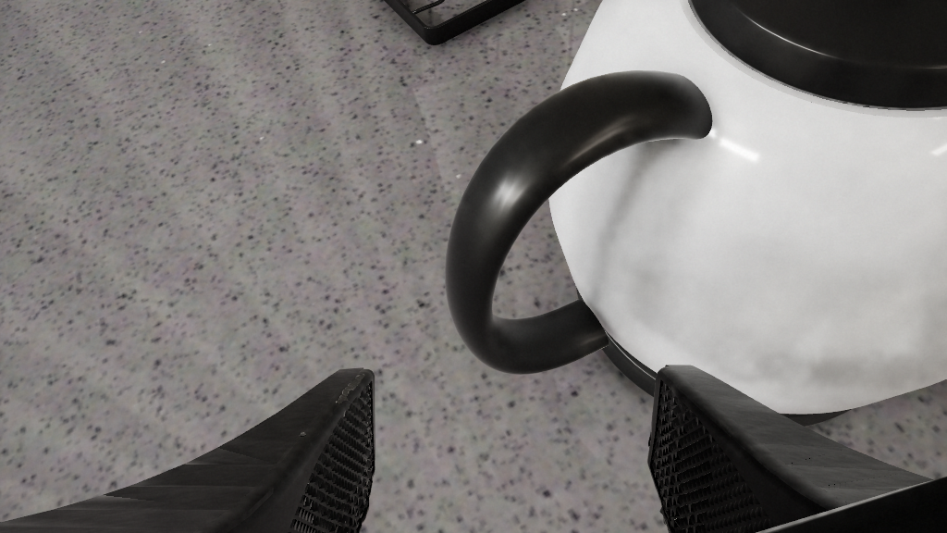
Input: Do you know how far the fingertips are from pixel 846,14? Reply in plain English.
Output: The straight-line distance between the gripper tips and pixel 846,14 is 4.7in.
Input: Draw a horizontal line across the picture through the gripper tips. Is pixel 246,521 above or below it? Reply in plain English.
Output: Pixel 246,521 appears below the gripper tips in the picture.
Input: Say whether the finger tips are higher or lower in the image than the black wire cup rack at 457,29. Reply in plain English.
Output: In the image, the finger tips appear lower than the black wire cup rack at 457,29.
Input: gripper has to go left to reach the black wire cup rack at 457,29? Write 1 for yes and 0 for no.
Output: 1
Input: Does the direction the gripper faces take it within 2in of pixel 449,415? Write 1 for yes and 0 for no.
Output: 0
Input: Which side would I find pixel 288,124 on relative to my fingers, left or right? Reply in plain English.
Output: To center on pixel 288,124, the arm must translate left.
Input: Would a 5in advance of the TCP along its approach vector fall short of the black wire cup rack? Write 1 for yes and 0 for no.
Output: 1
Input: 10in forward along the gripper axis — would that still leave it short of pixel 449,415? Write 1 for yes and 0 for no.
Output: 0
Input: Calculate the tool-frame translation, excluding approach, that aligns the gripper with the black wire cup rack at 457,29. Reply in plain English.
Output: In gripper coordinates, pointing the fingers straight at the black wire cup rack at 457,29 calls for a shift of 0.7in to the left and 3.4in up.
